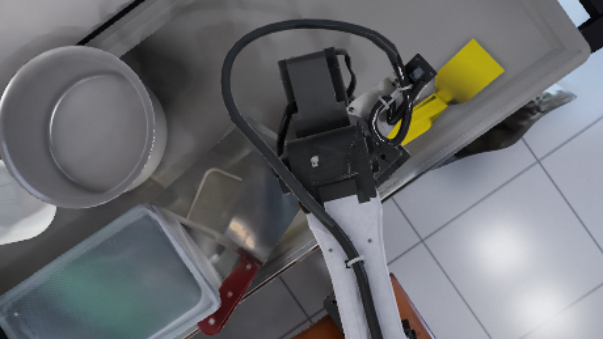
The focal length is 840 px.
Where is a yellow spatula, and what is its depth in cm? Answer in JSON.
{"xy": [463, 73], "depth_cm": 106.1}
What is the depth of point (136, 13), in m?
1.09
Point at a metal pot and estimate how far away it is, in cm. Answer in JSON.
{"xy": [98, 111], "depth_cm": 109.8}
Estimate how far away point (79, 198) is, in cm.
99.0
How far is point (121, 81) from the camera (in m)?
1.09
